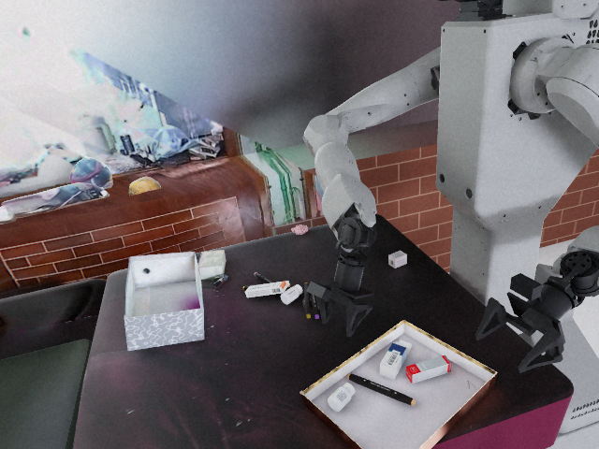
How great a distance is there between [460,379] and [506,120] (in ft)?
1.907

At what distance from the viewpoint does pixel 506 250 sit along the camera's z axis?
3.759ft

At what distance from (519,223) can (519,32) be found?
464 mm

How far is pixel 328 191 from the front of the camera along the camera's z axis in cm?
100.6

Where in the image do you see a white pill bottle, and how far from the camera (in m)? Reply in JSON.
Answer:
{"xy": [346, 392], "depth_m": 0.885}

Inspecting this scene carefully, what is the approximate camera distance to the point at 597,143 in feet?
3.013

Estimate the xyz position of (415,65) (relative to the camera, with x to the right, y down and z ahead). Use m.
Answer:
(0.322, -0.444, 1.210)

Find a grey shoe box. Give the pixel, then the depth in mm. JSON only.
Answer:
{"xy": [177, 310], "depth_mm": 1235}

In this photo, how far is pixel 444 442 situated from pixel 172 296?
83.1 cm

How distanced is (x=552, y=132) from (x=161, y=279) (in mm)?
1142

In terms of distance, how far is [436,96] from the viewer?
48.20 inches

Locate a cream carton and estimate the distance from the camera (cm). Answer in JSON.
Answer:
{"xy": [212, 266], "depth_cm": 137.0}

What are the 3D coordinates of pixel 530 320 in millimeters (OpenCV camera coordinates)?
(397, 165, 748)

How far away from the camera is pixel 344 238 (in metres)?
0.894

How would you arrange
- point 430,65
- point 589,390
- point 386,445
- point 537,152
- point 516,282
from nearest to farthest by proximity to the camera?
point 516,282
point 386,445
point 537,152
point 430,65
point 589,390

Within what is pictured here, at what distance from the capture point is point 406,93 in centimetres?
120.1

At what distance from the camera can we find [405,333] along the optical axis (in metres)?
1.066

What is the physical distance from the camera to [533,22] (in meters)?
0.903

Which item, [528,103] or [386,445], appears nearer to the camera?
[386,445]
